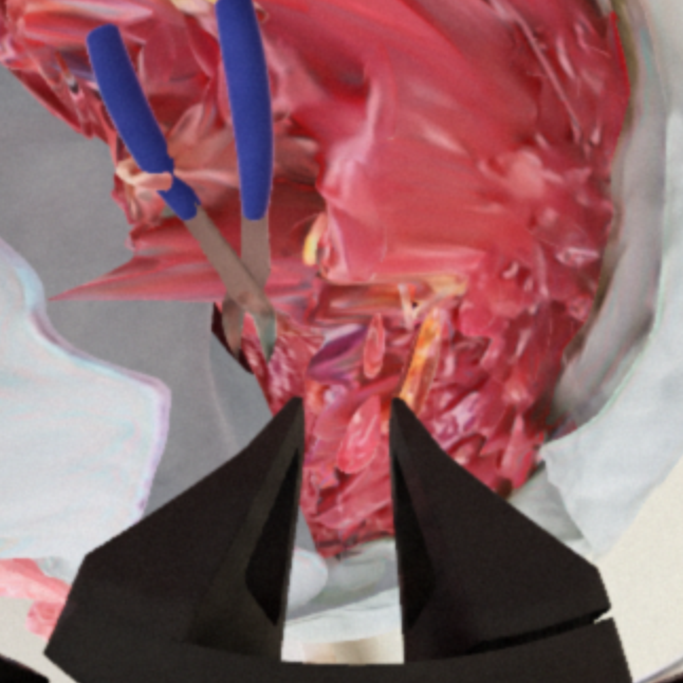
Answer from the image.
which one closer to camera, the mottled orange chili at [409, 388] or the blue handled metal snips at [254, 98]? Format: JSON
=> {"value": "blue handled metal snips"}
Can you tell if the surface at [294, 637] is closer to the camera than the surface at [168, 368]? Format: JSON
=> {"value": false}
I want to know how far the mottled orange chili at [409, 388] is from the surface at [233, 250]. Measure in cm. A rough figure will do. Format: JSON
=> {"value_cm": 16}
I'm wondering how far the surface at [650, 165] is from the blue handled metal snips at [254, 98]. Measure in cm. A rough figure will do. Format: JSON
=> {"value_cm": 15}
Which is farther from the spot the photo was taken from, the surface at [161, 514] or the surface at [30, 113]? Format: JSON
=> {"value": "surface at [30, 113]"}
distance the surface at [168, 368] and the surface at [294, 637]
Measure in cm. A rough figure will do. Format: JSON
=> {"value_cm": 26}
